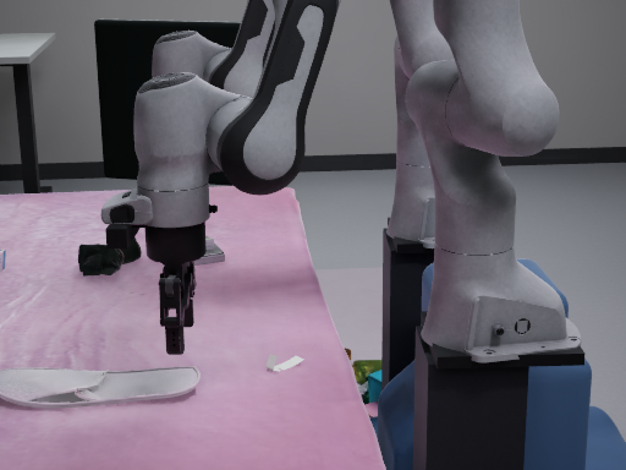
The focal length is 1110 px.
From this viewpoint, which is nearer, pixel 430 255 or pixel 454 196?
pixel 454 196

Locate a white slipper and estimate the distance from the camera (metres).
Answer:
[39,388], 1.418 metres

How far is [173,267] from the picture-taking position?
1.36m

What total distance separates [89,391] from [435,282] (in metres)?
0.49

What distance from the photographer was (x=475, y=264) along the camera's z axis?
150.5 centimetres

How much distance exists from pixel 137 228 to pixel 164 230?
80mm

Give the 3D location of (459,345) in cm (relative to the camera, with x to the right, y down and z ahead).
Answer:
(20.1, 15.2, 152.7)

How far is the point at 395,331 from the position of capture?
6.736 feet

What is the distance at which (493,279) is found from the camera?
151.1cm

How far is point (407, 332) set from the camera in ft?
6.74

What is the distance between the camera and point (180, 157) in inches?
51.98

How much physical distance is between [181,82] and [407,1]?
69.5cm

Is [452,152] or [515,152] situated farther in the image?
[452,152]

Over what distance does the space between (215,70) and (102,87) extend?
1375 millimetres

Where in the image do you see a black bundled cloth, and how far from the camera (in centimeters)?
(108, 264), 187.1 centimeters

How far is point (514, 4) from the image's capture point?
4.642 ft

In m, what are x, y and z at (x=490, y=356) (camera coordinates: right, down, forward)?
(0.241, 0.165, 1.505)

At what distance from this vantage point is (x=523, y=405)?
155.4 centimetres

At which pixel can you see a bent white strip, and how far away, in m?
(270, 359), 1.512 m
